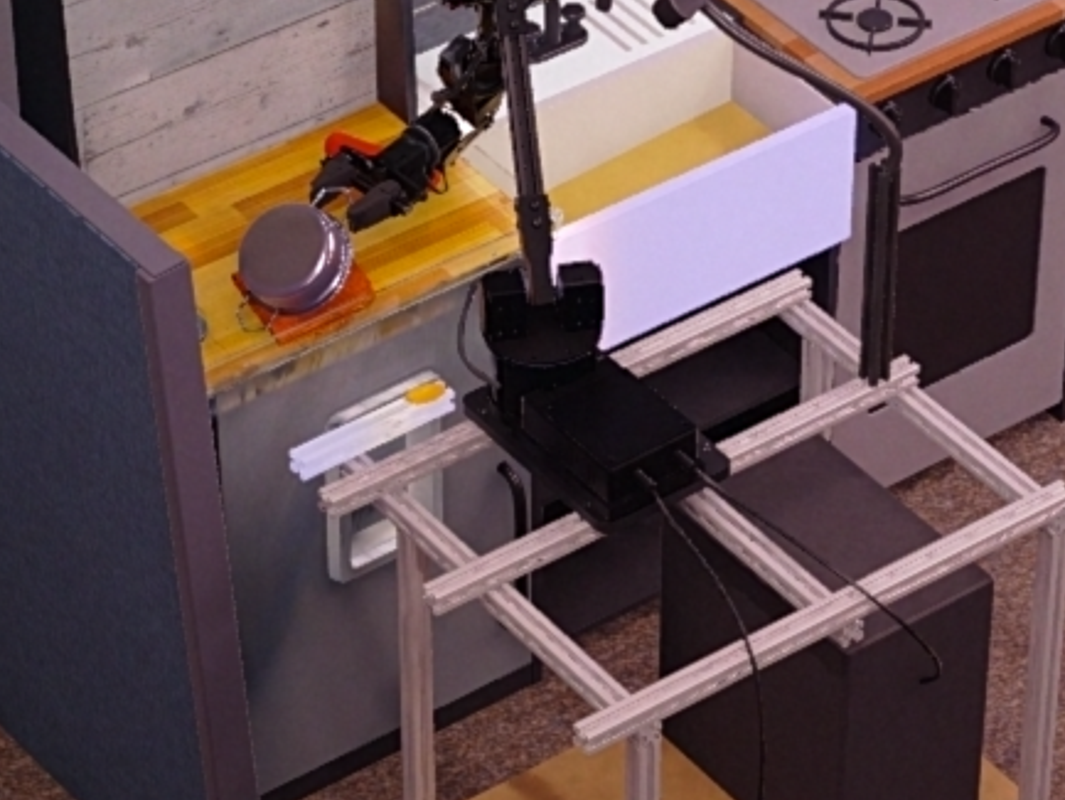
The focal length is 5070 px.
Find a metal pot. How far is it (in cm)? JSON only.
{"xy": [308, 274], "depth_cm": 418.4}
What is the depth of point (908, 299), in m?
4.740
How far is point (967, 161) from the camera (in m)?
4.684
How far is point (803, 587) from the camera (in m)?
4.026
